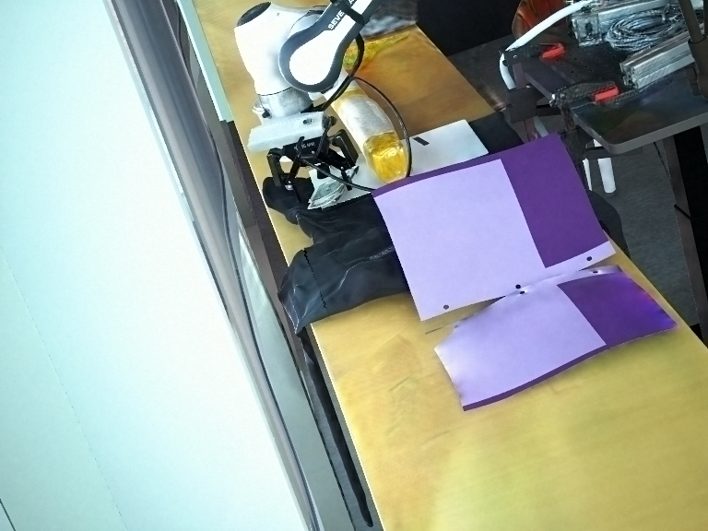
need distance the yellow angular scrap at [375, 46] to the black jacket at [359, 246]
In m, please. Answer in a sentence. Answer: The yellow angular scrap at [375, 46] and the black jacket at [359, 246] are 1.04 meters apart.
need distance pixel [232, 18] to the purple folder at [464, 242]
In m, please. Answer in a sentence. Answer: Pixel [232, 18] and the purple folder at [464, 242] are 1.89 meters apart.
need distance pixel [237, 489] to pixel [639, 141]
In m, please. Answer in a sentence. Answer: Pixel [237, 489] and pixel [639, 141] are 1.18 meters apart.
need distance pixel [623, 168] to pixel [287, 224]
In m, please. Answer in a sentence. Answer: Pixel [623, 168] and pixel [287, 224] are 1.71 meters apart.
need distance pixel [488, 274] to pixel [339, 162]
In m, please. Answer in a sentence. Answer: Pixel [488, 274] and pixel [339, 162] are 0.49 meters apart.
